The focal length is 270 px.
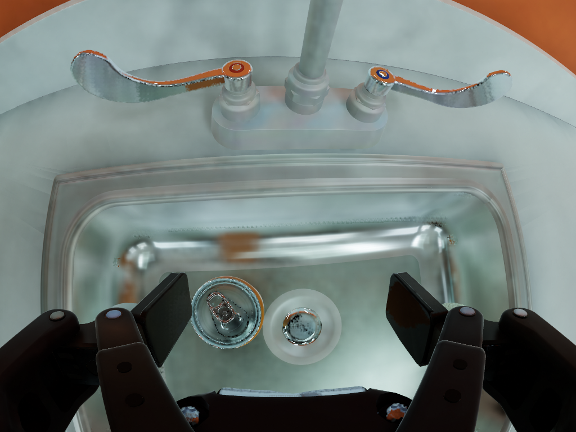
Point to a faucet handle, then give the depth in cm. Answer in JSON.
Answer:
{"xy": [100, 73], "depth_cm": 11.4}

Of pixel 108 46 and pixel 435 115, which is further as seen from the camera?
pixel 435 115

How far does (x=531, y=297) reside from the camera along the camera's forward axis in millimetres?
193

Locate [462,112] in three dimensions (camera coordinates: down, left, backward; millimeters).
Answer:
(-123, -208, -254)

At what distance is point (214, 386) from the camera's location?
248 millimetres

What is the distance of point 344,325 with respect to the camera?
284 millimetres

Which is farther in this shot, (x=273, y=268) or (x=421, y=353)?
(x=273, y=268)

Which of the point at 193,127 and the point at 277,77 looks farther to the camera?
the point at 277,77

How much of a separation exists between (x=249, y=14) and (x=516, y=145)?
1.172ft

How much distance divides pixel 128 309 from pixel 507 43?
412 millimetres

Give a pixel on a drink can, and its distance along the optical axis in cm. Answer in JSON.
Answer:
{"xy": [221, 302], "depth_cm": 18.4}

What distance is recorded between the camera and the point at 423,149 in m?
0.229

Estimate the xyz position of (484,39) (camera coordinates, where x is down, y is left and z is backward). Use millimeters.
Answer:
(-202, -225, -197)

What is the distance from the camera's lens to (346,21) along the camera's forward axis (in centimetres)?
20.4

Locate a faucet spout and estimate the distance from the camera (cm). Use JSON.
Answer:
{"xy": [328, 19], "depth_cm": 11.9}

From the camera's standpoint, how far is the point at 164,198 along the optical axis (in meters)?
0.193

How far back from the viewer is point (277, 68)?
24.1 cm

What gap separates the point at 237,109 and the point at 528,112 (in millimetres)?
455

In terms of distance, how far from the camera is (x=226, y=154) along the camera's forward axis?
0.678 feet

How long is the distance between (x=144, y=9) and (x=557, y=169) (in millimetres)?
572
